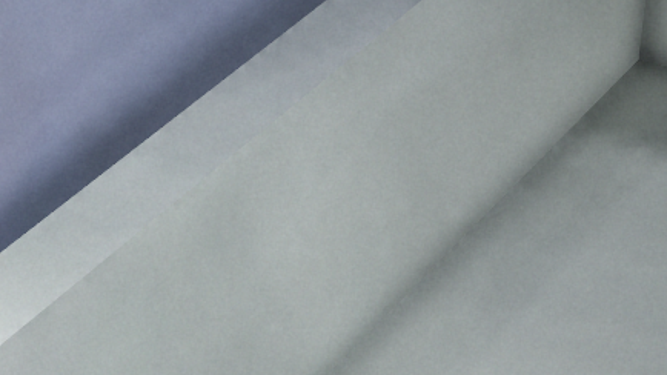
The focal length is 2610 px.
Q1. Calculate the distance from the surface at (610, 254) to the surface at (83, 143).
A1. Approx. 16.2 centimeters

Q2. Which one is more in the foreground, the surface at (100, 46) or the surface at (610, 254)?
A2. The surface at (100, 46)

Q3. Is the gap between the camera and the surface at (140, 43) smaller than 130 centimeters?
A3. Yes

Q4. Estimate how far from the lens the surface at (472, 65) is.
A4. Approx. 61.7 centimeters

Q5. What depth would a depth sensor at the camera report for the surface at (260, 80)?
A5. Approx. 53.9 centimeters

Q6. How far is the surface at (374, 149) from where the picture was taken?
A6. Approx. 57.5 centimeters

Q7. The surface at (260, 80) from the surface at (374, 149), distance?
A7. Approx. 4.6 centimeters

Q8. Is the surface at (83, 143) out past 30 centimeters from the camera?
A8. Yes

